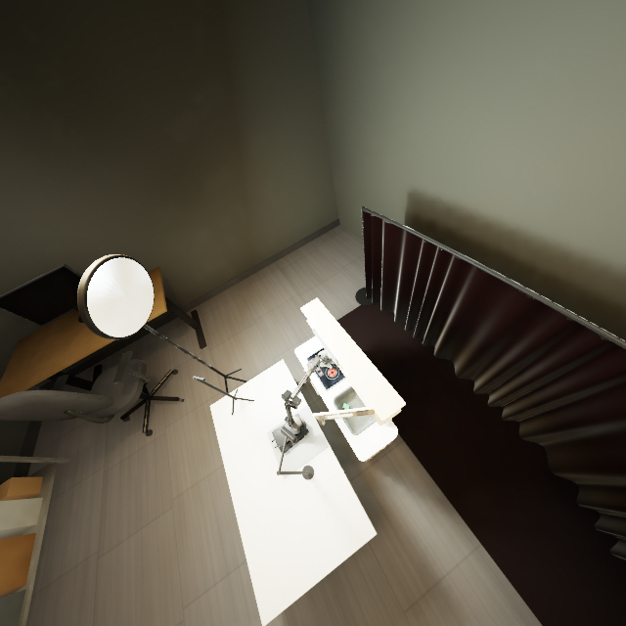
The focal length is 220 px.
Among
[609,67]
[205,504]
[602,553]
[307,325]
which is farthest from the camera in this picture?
[307,325]

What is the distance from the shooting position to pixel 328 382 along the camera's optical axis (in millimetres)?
1421

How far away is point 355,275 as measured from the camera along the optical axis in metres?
2.655

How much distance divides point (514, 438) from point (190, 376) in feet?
9.251

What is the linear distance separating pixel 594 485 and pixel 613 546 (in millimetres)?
285

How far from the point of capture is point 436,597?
119.0cm

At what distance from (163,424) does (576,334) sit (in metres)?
2.966

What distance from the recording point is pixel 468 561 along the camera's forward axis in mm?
1233

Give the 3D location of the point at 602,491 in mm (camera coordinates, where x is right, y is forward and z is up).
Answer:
(1511, 1154, -933)

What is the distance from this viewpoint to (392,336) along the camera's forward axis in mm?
2091

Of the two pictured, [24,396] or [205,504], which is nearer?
[24,396]

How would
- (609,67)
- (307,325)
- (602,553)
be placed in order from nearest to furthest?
1. (609,67)
2. (602,553)
3. (307,325)

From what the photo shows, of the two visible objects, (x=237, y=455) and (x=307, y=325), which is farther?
(x=307, y=325)

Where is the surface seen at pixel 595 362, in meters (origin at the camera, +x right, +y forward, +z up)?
(1.160, 0.908, -0.203)

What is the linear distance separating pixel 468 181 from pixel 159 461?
10.545 feet

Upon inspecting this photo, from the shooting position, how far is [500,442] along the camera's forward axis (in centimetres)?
148.5

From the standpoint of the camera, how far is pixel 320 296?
8.490 feet

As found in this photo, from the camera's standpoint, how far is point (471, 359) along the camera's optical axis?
1.499m

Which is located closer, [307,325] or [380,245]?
[380,245]

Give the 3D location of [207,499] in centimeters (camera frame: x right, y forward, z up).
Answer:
(-80.4, 168.7, -142.4)

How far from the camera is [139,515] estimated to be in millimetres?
1728

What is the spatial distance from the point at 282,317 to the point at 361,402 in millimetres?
1440

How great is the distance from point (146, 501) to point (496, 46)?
11.736 ft
